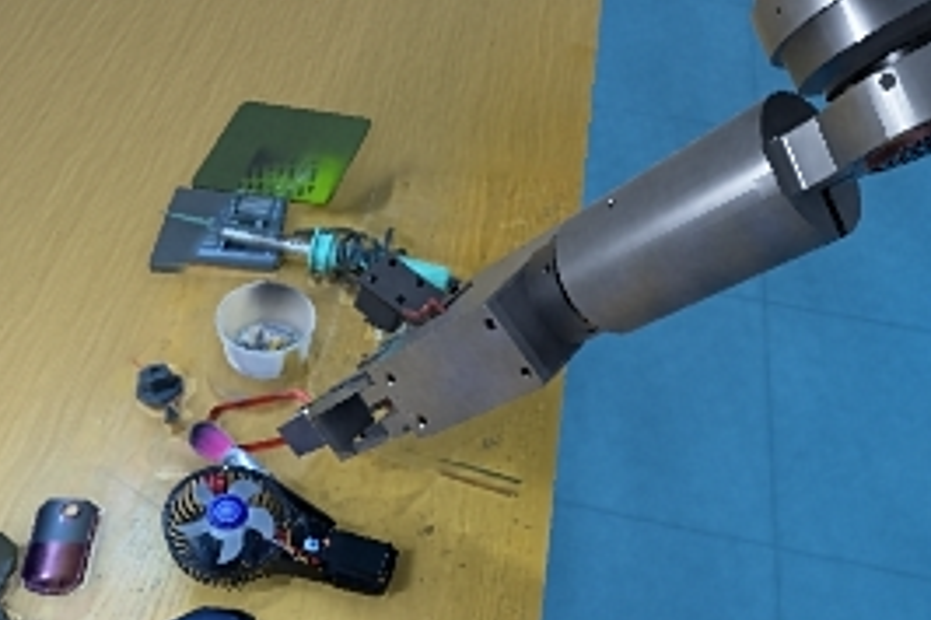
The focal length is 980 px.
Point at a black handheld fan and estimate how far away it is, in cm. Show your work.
Pixel: (344, 551)
Opposite edges: (161, 523), (356, 533)
Size in the image = sqrt((356 - 161)^2 + (533 - 523)^2) = 195 px
Real size: about 11.7 cm
Distance from the camera = focal length * real size / size in the image = 980 * 11.7 / 195 = 58.8 cm
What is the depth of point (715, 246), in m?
0.314
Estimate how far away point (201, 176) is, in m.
0.808
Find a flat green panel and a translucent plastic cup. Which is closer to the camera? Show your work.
Flat green panel: pixel (267, 152), depth: about 83.1 cm
Translucent plastic cup: pixel (271, 306), depth: about 70.7 cm
Depths: 70.7 < 83.1
Closer: translucent plastic cup
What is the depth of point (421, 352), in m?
0.401
